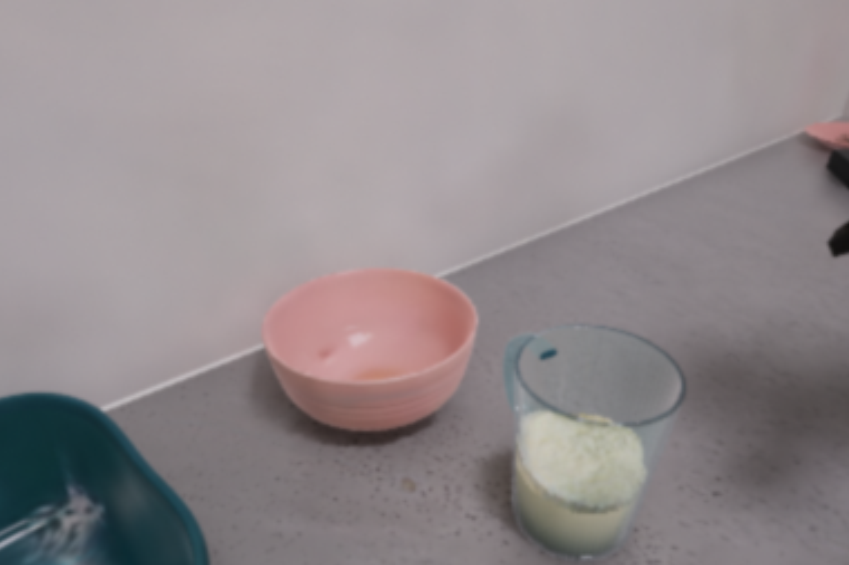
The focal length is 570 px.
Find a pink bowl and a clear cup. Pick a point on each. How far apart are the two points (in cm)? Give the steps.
Pink bowl: at (407, 327), depth ≈ 46.5 cm
Clear cup: at (590, 503), depth ≈ 27.9 cm
Gap across the image ≈ 13.2 cm
Depth gap = 46.5 − 27.9 = 18.6 cm
Distance = √(gap across the image² + depth gap²) = √(13.2² + 18.6²) = 22.8 cm
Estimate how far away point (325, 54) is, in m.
0.42
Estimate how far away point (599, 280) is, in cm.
58.9
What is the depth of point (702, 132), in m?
0.85
